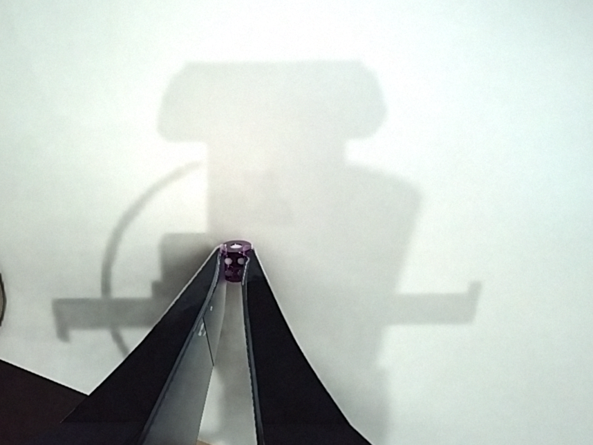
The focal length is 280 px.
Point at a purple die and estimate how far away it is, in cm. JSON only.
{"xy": [233, 258], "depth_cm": 10.1}
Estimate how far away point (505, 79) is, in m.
0.10
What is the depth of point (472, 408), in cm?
12.9
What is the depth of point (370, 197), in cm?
11.0
